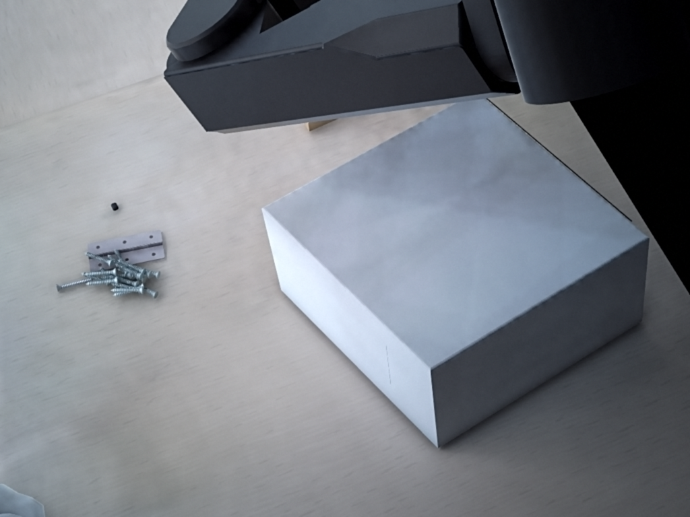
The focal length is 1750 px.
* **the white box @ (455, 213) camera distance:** 149 cm.
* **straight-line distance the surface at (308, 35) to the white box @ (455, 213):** 25 cm.
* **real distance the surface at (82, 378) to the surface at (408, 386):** 31 cm.
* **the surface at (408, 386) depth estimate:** 148 cm.
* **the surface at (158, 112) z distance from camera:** 176 cm.
